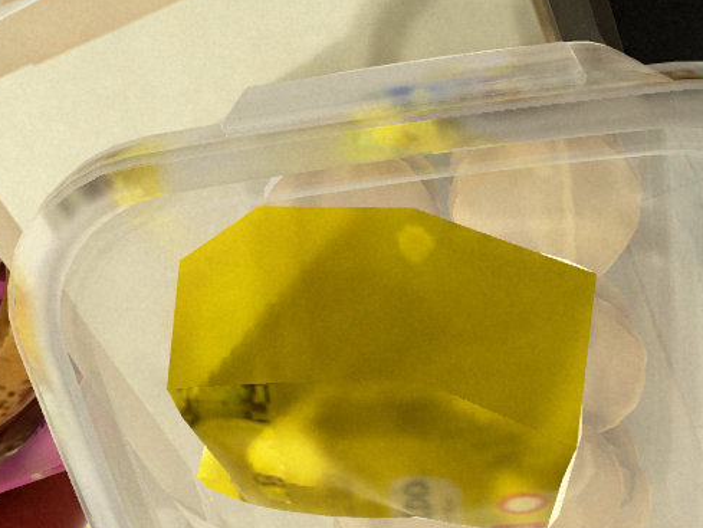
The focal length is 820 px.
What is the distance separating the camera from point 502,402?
0.10 meters

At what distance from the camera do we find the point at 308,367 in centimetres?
10.5

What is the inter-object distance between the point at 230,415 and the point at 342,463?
16 mm

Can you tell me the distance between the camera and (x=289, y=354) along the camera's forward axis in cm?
10.6

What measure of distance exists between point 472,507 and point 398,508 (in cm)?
1.1

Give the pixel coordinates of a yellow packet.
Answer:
[429, 307]

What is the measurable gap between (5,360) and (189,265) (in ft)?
0.86

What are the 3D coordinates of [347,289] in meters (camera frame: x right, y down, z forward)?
(0.000, 0.003, 0.110)

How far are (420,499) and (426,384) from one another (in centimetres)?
1.9

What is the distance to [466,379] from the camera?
0.10 metres

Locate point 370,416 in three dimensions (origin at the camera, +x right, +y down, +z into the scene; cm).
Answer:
(0.3, 1.9, 10.3)

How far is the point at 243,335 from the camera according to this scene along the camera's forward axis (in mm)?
110

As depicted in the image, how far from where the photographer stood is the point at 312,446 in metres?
0.11

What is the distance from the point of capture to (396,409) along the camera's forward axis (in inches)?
4.07

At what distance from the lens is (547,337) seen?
108 millimetres
